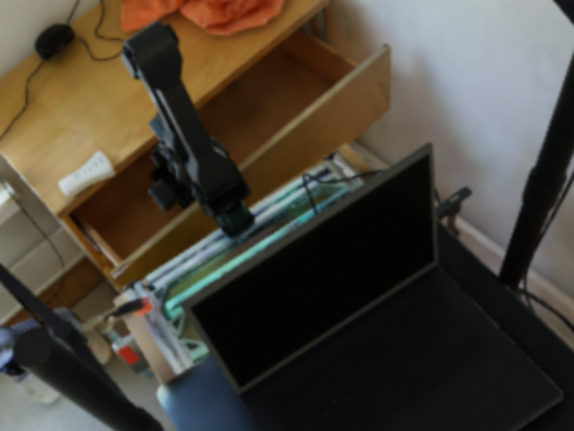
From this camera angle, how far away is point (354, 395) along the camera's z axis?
2.840 ft

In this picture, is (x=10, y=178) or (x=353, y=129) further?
(x=10, y=178)

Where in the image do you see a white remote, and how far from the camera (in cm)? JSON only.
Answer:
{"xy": [66, 184], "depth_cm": 135.4}

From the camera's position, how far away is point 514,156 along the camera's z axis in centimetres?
153.5

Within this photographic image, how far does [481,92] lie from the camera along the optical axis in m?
1.49

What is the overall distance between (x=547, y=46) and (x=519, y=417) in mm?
729

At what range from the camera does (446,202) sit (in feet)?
3.78

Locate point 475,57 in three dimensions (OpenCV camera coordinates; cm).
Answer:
(38.1, -31.6, 143.1)

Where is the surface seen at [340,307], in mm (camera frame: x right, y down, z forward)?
(72, 129, 888)

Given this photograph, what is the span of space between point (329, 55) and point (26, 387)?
4.121 feet

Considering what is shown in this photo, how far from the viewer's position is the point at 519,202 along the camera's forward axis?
5.336 feet

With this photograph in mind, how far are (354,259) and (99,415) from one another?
39.4cm

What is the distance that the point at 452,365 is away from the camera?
873mm

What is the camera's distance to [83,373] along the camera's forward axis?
522mm

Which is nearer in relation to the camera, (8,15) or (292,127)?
(292,127)

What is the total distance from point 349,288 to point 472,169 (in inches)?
36.37

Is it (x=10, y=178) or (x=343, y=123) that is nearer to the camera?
(x=343, y=123)

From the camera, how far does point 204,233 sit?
1427 millimetres

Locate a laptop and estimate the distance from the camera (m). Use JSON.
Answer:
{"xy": [387, 395], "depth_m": 0.860}
